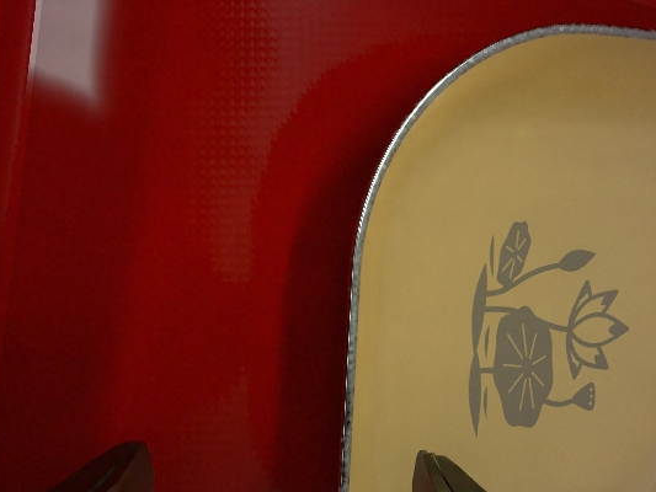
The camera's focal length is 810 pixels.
Give the depth of the spot at pixel [629, 112] relative to the camera.
The image puts the spot at pixel [629, 112] at a depth of 0.200 m.

Say whether the spot at pixel [252, 265] is located less than 0.39 m from the camera that shot this. (yes/no)
yes

Distance between the spot at pixel [293, 338] and the spot at pixel [195, 250] please
The Euclidean distance from the spot at pixel [293, 338] to the spot at pixel [195, 250] measures 0.031 m.

